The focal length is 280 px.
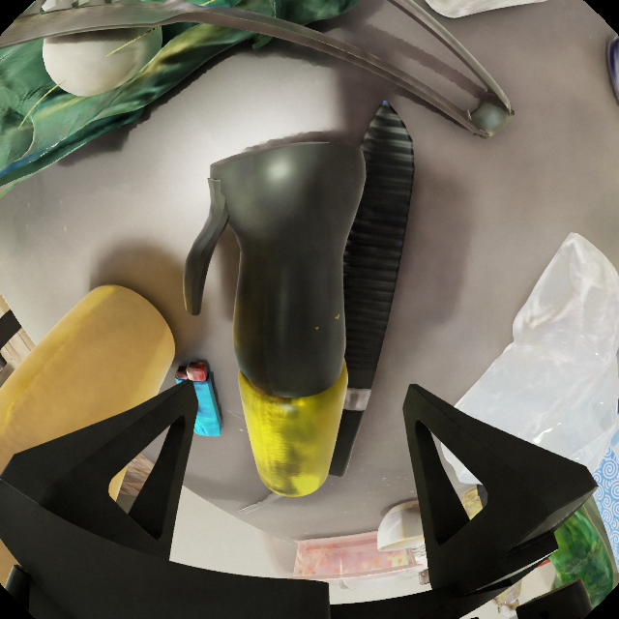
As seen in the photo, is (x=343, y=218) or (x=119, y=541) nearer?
(x=119, y=541)

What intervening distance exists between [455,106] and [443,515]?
168mm

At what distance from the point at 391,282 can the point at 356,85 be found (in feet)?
0.338

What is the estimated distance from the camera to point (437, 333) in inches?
6.97

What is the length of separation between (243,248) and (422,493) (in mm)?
112

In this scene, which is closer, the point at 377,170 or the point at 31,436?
the point at 31,436

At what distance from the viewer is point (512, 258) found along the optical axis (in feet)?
0.482

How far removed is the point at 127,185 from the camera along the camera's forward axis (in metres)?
0.122

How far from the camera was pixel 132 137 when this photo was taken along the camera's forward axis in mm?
109

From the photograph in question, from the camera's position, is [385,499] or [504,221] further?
[385,499]

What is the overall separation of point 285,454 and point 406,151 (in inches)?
6.66

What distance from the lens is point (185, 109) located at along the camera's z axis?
0.104 meters

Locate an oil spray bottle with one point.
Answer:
(295, 456)

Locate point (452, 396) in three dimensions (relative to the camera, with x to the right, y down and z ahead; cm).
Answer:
(12.2, 7.4, 21.5)

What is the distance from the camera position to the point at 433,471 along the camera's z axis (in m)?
0.083

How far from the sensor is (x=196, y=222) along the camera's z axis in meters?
0.137

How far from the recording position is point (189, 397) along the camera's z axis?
0.100 m

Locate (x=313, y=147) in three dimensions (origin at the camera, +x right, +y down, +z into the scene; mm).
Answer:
(1, -46, 72)
